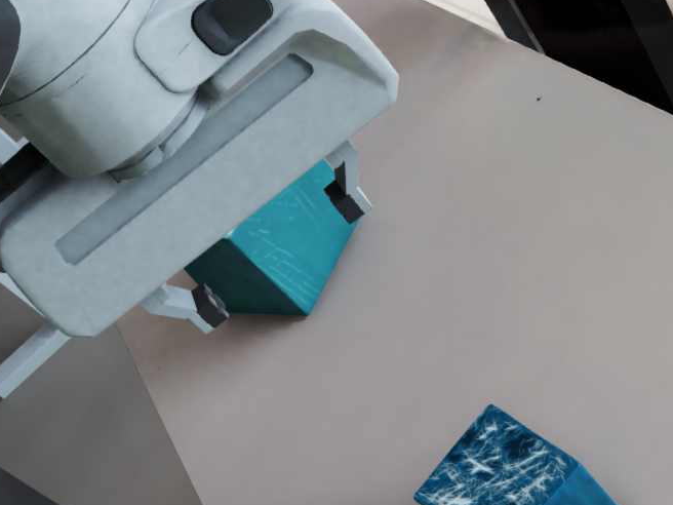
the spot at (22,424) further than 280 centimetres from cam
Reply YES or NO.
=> NO.
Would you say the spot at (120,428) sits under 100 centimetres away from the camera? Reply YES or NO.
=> NO.
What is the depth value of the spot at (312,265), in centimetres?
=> ~63.8 centimetres.
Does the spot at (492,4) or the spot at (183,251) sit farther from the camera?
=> The spot at (492,4).
